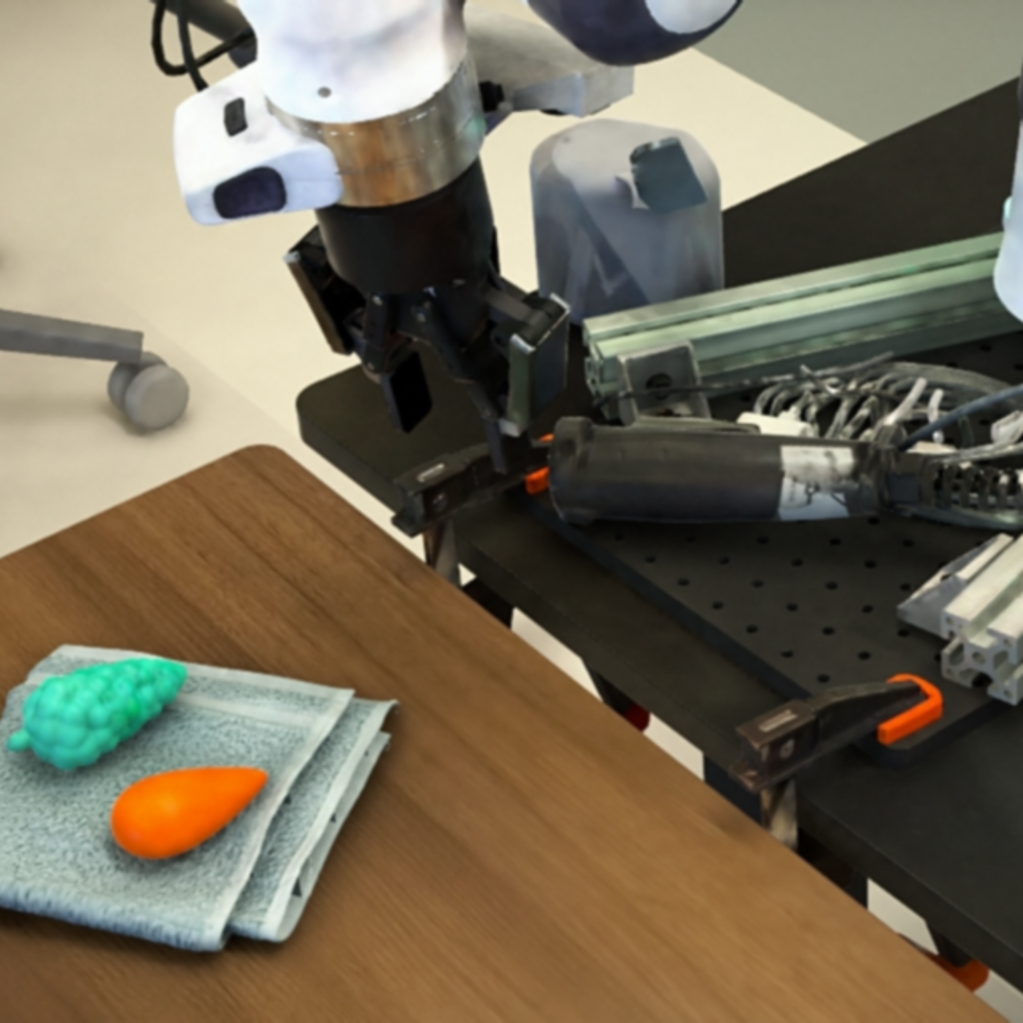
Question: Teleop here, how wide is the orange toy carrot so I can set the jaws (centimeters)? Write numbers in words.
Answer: Three centimetres

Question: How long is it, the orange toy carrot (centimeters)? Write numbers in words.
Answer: Seven centimetres

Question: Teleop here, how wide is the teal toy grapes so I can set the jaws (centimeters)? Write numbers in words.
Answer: Four centimetres

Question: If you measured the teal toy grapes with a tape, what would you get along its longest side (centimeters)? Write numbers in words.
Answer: Eight centimetres

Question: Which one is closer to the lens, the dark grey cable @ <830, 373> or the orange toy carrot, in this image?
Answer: The orange toy carrot

